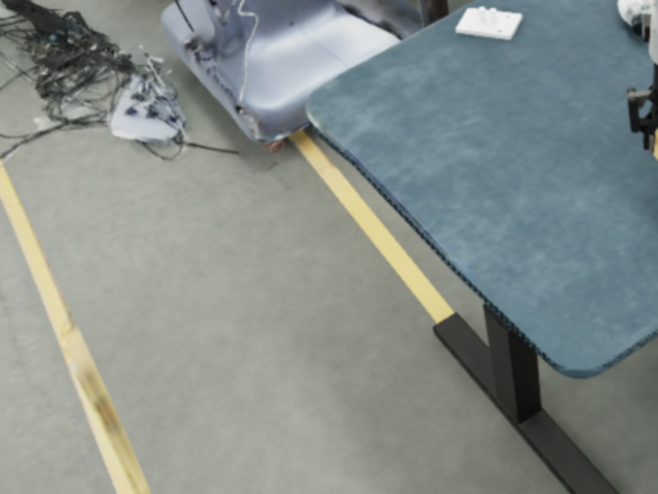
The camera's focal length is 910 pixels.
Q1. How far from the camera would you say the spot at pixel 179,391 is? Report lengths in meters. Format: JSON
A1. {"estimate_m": 2.19}

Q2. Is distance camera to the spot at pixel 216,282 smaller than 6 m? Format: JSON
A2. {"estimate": true}

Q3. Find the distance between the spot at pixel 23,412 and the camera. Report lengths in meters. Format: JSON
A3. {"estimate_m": 2.25}

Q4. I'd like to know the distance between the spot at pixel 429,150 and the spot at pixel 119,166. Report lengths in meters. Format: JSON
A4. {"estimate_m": 1.53}

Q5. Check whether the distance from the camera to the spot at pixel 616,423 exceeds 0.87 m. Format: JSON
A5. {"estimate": true}

